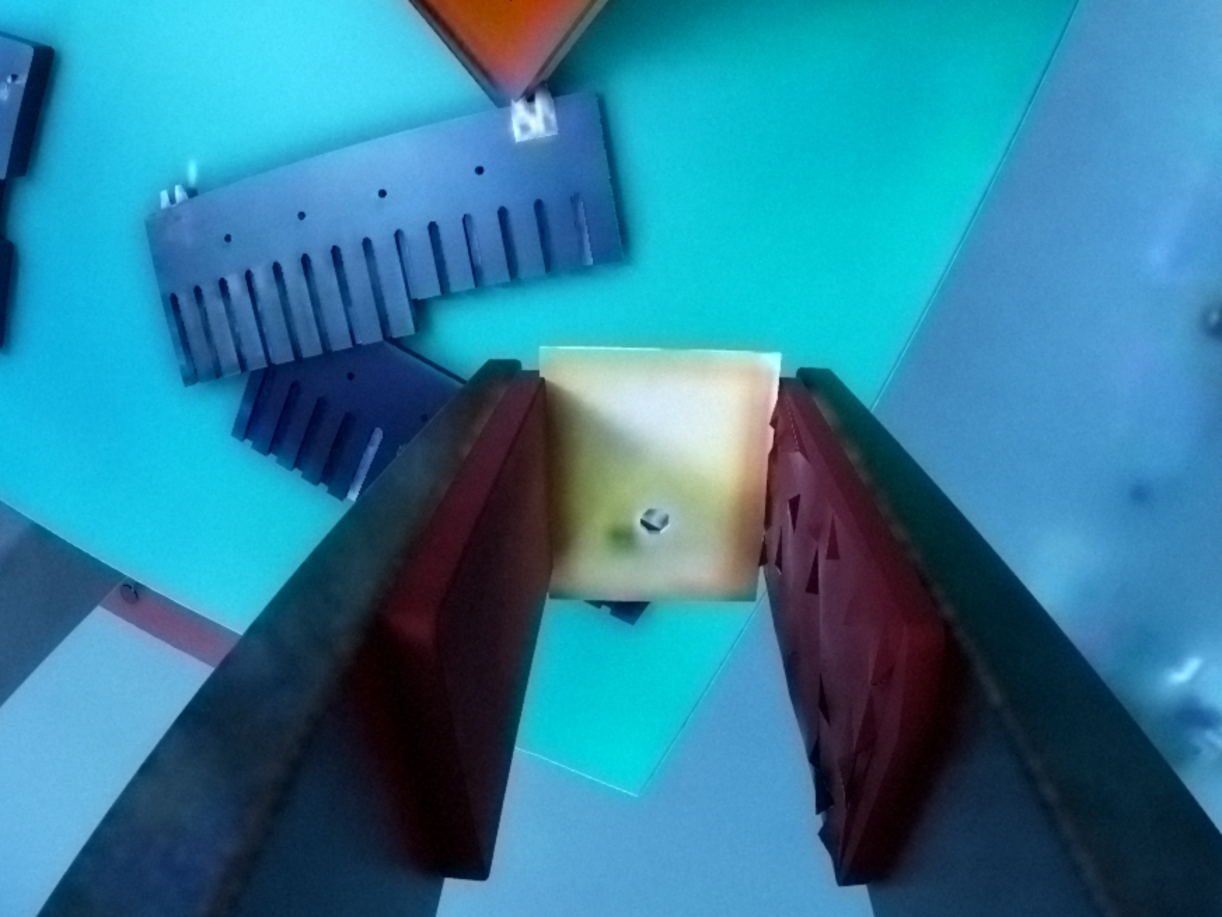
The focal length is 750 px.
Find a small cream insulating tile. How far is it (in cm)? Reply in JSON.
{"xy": [695, 421], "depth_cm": 7.2}
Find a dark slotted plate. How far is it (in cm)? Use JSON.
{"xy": [320, 296], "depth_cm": 20.4}
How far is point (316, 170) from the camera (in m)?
0.191
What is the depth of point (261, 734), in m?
0.024
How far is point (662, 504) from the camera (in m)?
0.075
